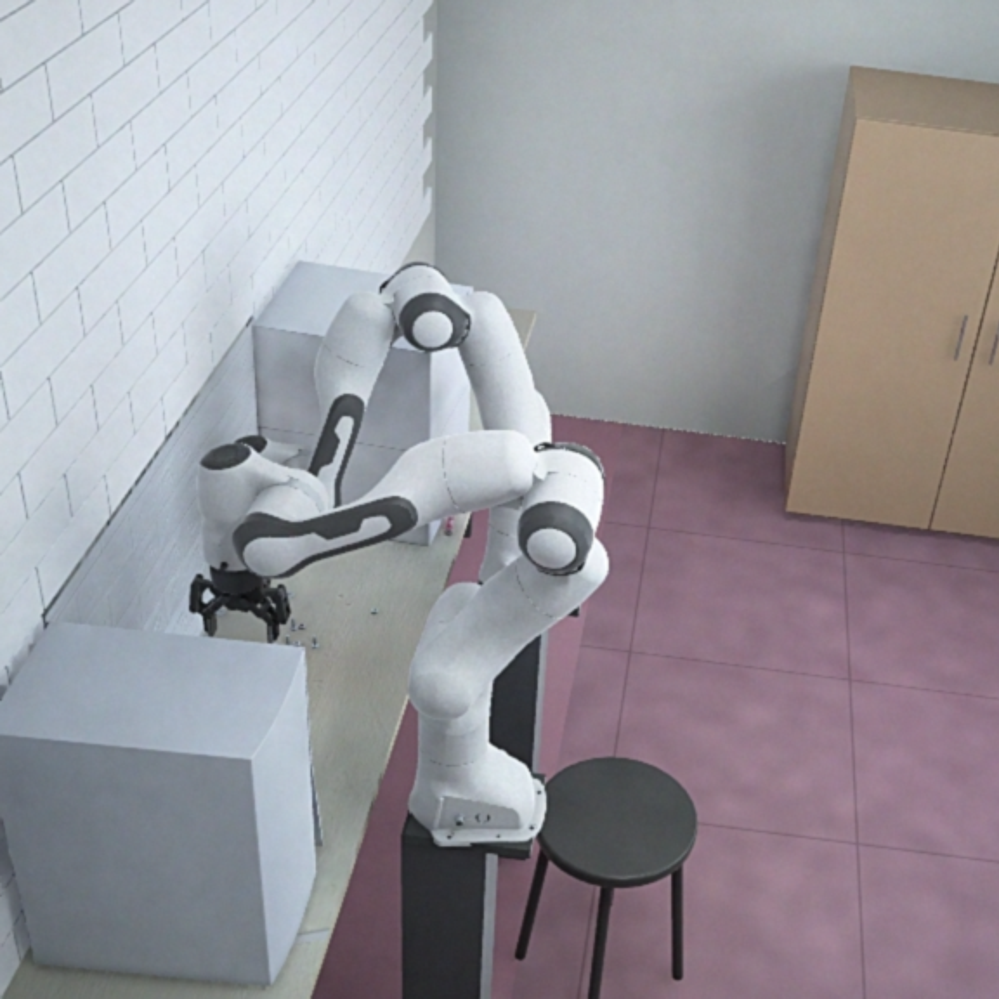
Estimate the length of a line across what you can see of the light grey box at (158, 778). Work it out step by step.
Real size ≈ 50.1 cm
Endpoints: (140, 972), (172, 633)
Size in the image = √((172 - 140)² + (972 - 633)²) = 341 px
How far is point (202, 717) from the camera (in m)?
1.844
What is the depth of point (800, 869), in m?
3.295
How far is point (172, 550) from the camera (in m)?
2.442
